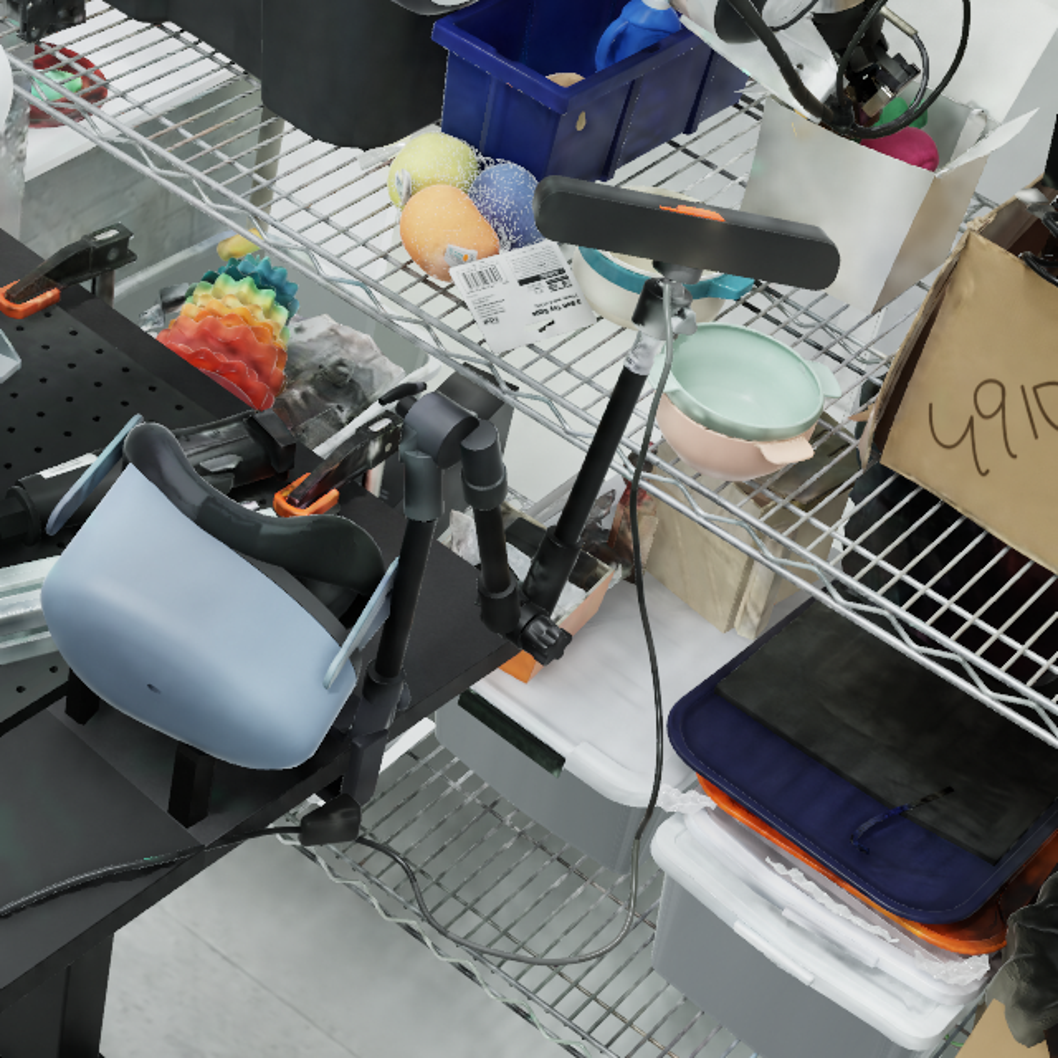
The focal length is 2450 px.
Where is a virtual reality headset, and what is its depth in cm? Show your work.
Pixel: (276, 609)
Opposite edges: (48, 522), (358, 678)
Apparent span = sqrt((358 - 48)^2 + (678 - 522)^2) = 347 px
True span: about 19.3 cm
Depth = focal length * true span / apparent span = 2450 * 19.3 / 347 = 136.3 cm
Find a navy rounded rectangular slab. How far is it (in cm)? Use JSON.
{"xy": [906, 858], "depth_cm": 203.3}
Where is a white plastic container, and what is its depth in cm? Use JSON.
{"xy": [776, 878], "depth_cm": 204.2}
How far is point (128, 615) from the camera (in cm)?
129.0
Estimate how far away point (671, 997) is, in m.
2.348
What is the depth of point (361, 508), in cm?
160.8
